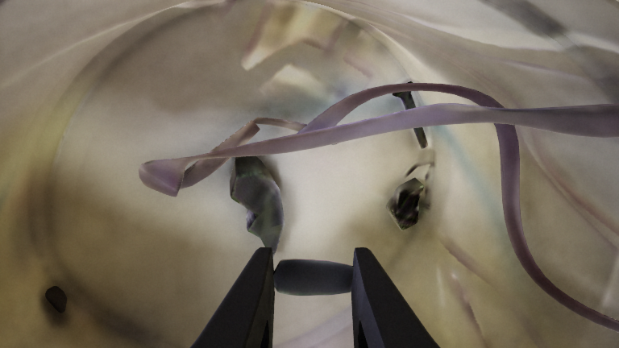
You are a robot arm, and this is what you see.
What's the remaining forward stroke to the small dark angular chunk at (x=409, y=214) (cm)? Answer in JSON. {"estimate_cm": 4.2}
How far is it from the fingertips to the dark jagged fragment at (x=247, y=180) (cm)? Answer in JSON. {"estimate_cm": 3.7}
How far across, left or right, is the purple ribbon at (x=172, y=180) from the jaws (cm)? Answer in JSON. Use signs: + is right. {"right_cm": -3.0}
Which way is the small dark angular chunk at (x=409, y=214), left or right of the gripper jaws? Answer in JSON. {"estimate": "right"}
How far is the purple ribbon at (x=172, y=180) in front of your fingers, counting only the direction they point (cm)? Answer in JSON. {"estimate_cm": 0.7}
